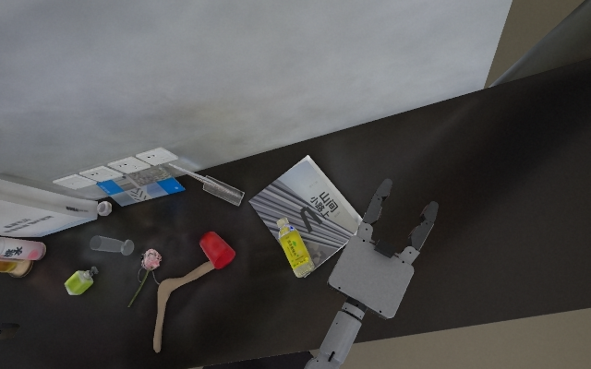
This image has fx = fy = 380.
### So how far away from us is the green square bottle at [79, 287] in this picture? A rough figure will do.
Roughly 125 centimetres.

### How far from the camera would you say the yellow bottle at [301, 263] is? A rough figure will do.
Roughly 104 centimetres.

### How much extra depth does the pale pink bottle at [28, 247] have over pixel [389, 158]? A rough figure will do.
Roughly 22 centimetres.

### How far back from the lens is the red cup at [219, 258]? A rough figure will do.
Roughly 117 centimetres.

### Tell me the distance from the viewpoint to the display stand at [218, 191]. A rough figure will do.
Roughly 124 centimetres.

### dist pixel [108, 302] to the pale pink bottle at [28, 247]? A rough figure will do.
Roughly 36 centimetres.

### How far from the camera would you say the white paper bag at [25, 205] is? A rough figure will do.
Roughly 111 centimetres.

